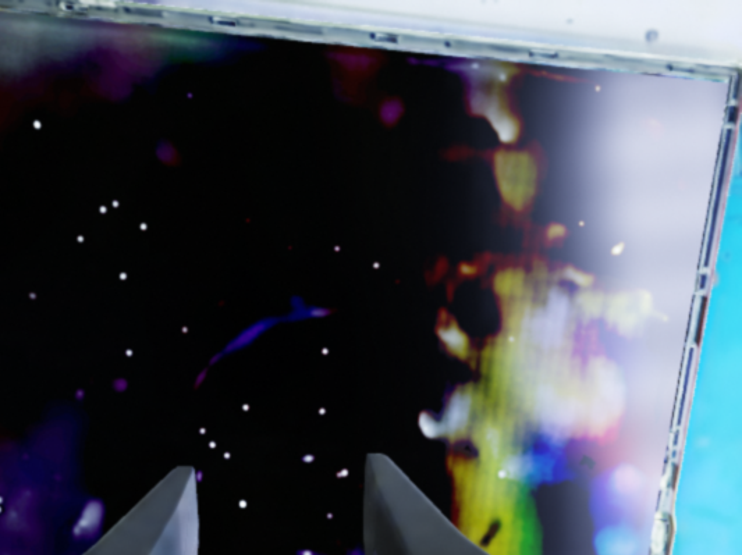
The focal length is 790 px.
the spot at column 549, row 424 approach depth from the fingertips: 70 millimeters
the spot at column 638, row 230 lateral offset from jaws: 87 millimeters to the right
fingertip aim correction toward the spot at column 103, row 162: 45 millimeters to the left; 27 millimeters up
EE-frame vertical error the spot at column 638, row 230: 11 millimeters up
side shift to align with the spot at column 549, row 424: 68 millimeters to the right
